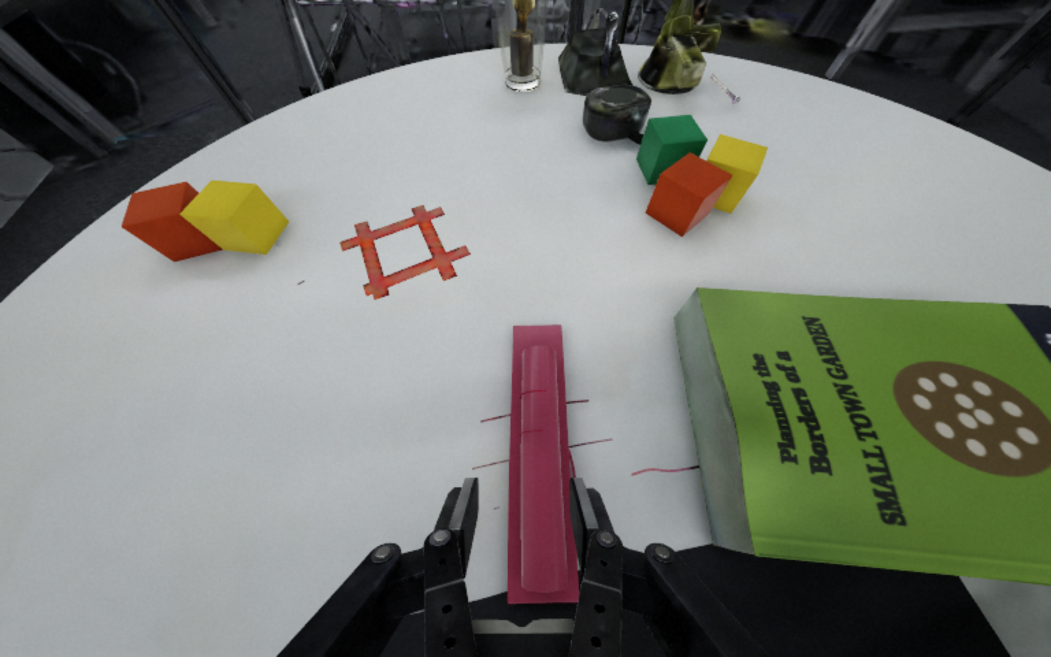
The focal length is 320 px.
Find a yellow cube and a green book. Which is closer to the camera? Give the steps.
Yellow cube: at (225, 222), depth ≈ 29.6 cm
Green book: at (864, 424), depth ≈ 19.4 cm
Depths: 19.4 < 29.6
Closer: green book
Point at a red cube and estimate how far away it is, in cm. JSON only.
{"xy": [160, 216], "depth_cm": 29.4}
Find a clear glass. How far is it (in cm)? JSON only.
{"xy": [523, 18], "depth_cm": 40.2}
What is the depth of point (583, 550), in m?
0.13
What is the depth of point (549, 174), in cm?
39.0
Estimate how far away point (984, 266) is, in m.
0.31
